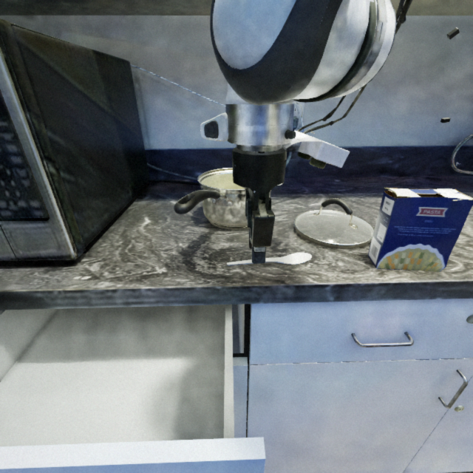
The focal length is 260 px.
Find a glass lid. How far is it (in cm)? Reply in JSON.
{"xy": [332, 230], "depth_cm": 52.1}
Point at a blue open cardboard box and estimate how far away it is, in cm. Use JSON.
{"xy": [407, 233], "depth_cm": 40.8}
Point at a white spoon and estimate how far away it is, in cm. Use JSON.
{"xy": [299, 256], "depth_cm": 46.9}
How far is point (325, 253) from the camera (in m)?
0.487
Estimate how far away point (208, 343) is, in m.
0.521
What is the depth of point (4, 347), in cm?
46.3
